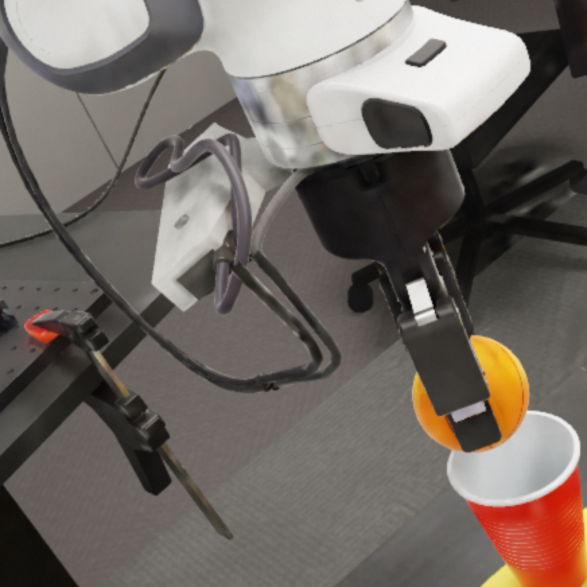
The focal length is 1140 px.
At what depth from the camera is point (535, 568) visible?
648mm

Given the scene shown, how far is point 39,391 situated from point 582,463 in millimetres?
412

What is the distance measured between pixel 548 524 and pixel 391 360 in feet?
5.838

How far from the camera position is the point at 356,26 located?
472mm

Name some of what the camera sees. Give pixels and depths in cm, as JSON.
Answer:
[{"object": "red party cup", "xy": [541, 535], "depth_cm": 62.8}]

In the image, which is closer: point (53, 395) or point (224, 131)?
point (224, 131)

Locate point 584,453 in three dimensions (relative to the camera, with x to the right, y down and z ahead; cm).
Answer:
(21.9, 12.0, 84.9)

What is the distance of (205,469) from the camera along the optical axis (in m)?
2.346

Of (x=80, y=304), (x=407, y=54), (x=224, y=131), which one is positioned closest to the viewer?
(x=407, y=54)

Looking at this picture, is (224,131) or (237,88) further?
(224,131)

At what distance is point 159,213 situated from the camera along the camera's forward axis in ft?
3.493

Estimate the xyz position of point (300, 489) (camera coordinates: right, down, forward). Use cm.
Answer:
(1.4, 37.2, 216.4)

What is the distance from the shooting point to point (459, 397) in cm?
53.5

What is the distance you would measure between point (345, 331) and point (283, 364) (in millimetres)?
157

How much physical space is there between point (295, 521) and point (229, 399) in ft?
1.632

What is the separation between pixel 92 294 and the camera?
948 mm

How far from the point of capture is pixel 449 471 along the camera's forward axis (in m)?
0.644

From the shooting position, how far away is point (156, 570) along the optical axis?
2139 millimetres
